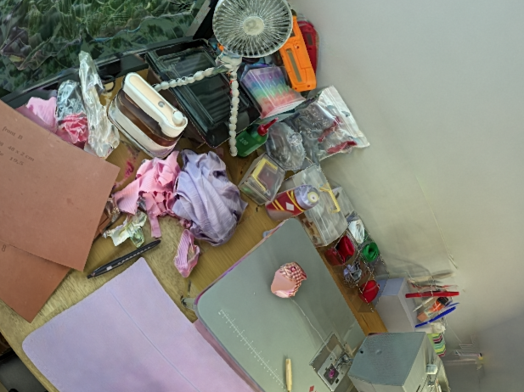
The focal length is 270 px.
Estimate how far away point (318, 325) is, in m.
0.456
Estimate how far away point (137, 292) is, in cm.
38.7
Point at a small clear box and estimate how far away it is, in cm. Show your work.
Position in the image: (259, 182)
Opposite edges: (251, 197), (274, 163)
Size in pixels = √((274 - 251)² + (197 - 163)²) = 41 px
True size ≈ 8.8 cm
Depth = focal length × true size / size in pixels = 270 × 8.8 / 41 = 58.0 cm
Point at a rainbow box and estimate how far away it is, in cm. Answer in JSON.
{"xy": [267, 80], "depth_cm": 51.8}
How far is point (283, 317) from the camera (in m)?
0.420
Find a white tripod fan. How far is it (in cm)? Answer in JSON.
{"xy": [248, 23], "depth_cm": 34.5}
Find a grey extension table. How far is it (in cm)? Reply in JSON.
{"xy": [265, 345], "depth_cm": 38.5}
